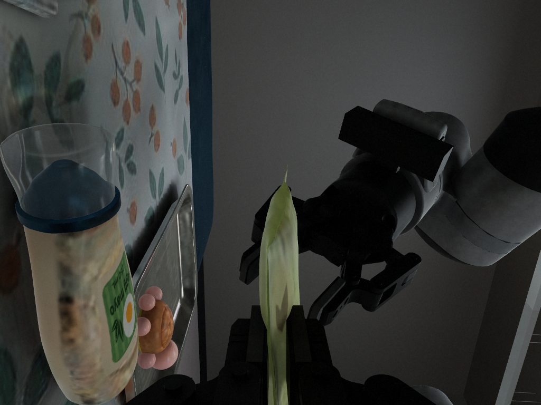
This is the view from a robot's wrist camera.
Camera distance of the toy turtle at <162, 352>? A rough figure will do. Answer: Approx. 46 centimetres.
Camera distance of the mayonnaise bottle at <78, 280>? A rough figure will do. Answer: Approx. 23 centimetres.
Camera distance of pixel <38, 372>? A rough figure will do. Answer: Approx. 26 centimetres.
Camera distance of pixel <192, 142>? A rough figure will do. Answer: Approx. 68 centimetres.
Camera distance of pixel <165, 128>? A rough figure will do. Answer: Approx. 52 centimetres.
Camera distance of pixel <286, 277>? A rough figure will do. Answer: Approx. 17 centimetres.
